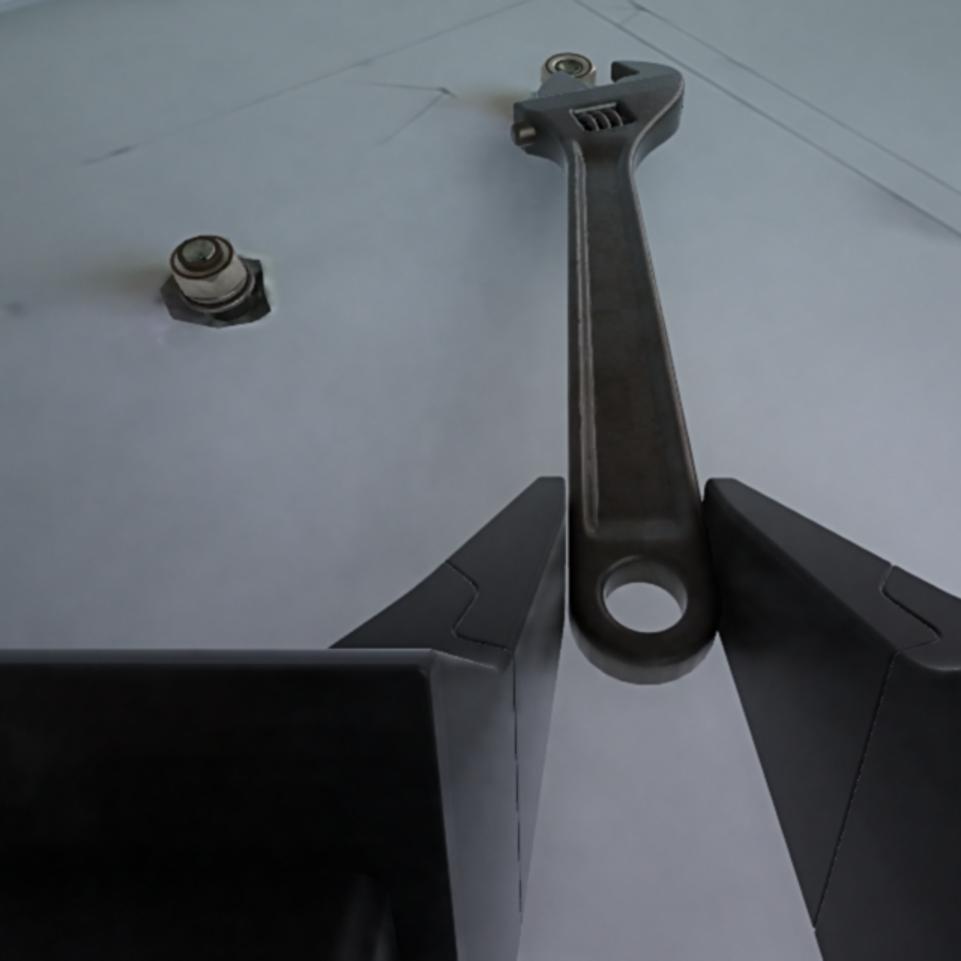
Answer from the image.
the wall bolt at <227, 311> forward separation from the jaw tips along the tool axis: 0.09 m.
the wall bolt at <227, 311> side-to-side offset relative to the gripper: 0.10 m to the left.
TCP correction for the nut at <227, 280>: 0.09 m to the left; 0.02 m up.
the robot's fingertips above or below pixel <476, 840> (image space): Above.
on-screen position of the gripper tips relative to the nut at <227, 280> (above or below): Below.
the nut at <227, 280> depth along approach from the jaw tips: 0.09 m.
